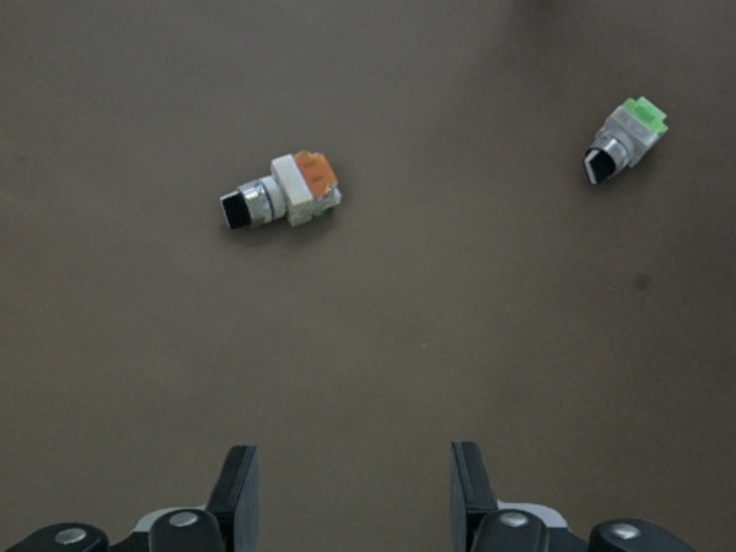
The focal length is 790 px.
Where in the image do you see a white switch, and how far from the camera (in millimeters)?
(627, 147), 577 millimeters

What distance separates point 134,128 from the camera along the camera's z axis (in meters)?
0.55

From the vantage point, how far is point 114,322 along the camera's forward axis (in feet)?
1.59

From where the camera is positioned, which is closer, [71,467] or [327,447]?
[71,467]

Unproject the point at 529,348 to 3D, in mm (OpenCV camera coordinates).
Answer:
(107, 48, 523)

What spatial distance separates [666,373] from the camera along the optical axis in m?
0.53

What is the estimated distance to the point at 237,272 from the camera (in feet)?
1.68

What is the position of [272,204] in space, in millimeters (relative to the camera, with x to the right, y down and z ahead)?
(-61, -46, 510)

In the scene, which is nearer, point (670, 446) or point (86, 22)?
point (670, 446)

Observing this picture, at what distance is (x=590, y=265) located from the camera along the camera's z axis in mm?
559

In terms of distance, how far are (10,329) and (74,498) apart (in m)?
0.11

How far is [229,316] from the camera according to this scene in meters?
0.50

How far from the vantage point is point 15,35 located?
56.2cm

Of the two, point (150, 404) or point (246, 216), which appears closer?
point (150, 404)

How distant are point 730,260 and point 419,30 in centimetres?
29.4

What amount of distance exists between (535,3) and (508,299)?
279 mm

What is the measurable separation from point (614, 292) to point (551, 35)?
23.2 centimetres

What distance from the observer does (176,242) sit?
51.4 centimetres
